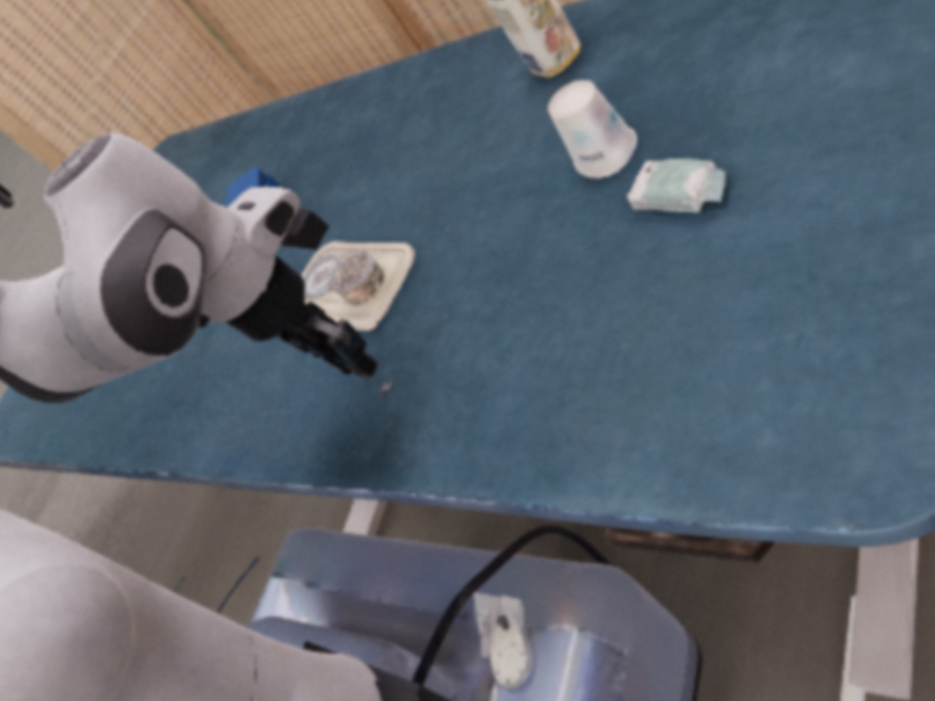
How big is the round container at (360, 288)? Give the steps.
True size ≈ 5.9 cm
Edge pixels: (339, 294), (374, 259)
Size in the image = √((374 − 339)² + (294 − 259)²) = 49 px
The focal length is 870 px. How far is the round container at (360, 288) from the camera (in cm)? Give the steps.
Distance = focal length × true size ÷ size in the image = 870 × 5.9 ÷ 49 = 104.8 cm
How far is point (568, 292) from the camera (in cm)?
85.2
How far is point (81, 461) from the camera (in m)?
1.200
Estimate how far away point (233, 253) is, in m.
0.711
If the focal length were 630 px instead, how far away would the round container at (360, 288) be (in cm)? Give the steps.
Distance = focal length × true size ÷ size in the image = 630 × 5.9 ÷ 49 = 75.9 cm
